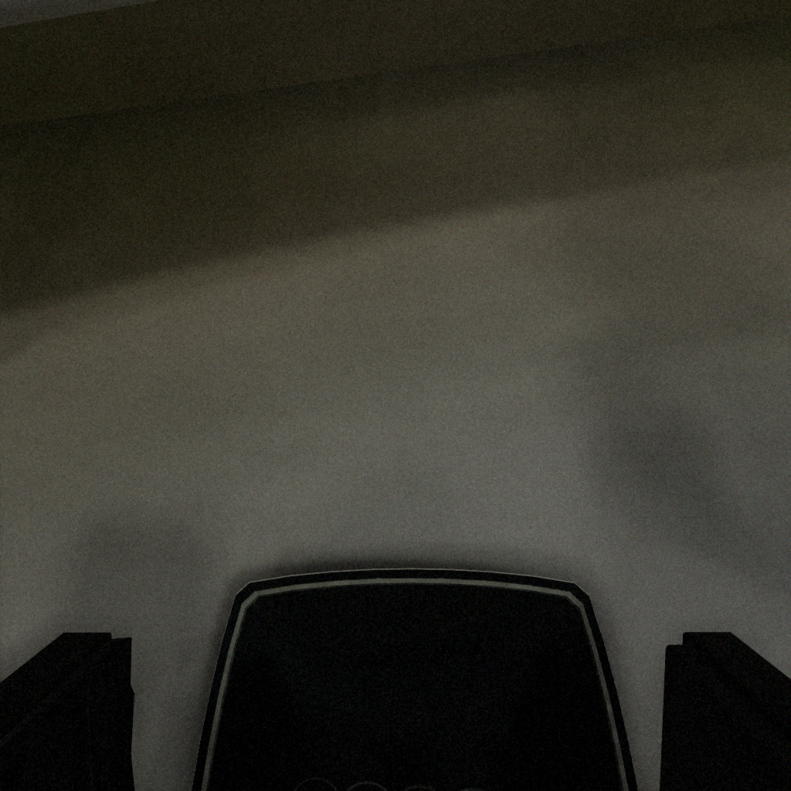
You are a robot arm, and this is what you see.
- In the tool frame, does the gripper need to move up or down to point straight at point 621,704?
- down
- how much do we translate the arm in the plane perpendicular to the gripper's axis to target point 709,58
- right 5.1 inches, up 6.9 inches
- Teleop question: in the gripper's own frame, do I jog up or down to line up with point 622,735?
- down
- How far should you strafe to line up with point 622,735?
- right 1.5 inches
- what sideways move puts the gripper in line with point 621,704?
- right 1.8 inches
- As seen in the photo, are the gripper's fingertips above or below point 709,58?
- below
